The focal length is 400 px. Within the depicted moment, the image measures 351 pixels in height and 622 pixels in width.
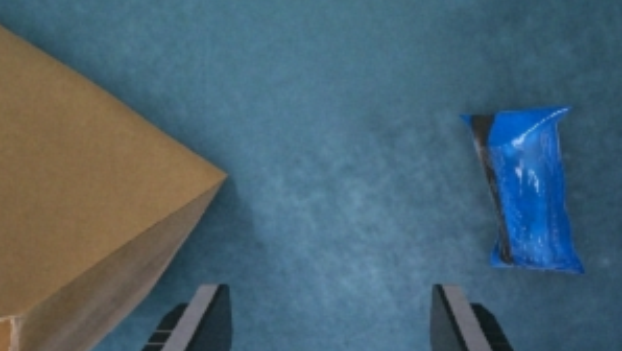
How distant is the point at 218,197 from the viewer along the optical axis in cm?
30.6

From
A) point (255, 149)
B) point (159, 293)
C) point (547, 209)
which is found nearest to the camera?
point (547, 209)

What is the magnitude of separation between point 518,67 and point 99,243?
0.785 feet

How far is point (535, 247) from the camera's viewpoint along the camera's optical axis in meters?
0.21

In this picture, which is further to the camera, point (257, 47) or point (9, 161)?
point (257, 47)

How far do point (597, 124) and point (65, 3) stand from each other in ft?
1.17

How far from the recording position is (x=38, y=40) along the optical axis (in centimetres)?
29.9

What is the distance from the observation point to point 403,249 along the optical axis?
28.1cm

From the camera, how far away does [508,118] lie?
207mm

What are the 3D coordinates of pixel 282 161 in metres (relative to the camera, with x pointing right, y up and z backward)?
(-0.018, 0.011, -0.282)

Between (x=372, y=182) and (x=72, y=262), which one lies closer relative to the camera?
(x=72, y=262)

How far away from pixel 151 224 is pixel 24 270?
0.197 feet

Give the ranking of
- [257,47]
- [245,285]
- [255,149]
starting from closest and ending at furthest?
[257,47] → [255,149] → [245,285]

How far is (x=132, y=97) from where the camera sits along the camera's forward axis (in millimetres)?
295

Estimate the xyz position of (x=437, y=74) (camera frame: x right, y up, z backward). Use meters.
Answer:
(0.078, 0.063, -0.234)

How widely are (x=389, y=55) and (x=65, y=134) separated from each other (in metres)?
0.20

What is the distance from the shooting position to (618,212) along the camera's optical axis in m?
0.23

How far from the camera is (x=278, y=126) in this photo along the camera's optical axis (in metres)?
0.27

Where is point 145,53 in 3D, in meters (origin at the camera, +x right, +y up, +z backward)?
(-0.113, 0.086, -0.280)

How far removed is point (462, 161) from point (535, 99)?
0.06 metres

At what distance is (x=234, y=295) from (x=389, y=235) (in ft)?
0.44

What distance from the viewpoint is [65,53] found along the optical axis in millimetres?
297
